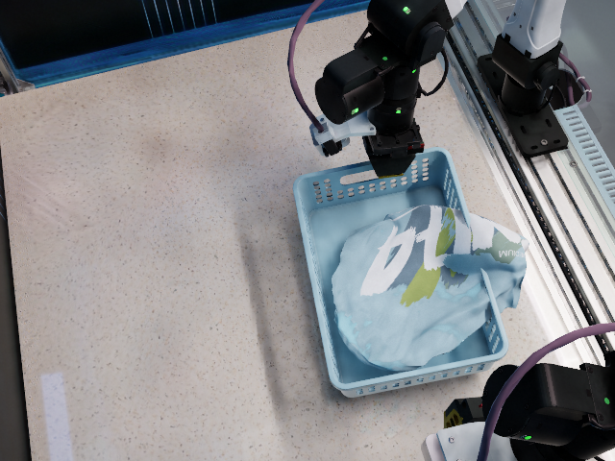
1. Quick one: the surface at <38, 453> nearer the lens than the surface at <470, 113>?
Yes.
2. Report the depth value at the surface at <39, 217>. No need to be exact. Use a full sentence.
In this image, the depth of the surface at <39, 217> is roughly 119cm.
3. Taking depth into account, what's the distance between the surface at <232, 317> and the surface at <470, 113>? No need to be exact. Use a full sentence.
The surface at <232, 317> and the surface at <470, 113> sit about 50cm from each other.
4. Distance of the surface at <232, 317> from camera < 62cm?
No.
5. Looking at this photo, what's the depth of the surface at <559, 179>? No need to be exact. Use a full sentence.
The surface at <559, 179> appears at a camera distance of 120cm.
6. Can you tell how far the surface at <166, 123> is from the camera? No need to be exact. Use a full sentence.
From the look of it, the surface at <166, 123> is 127cm from the camera.
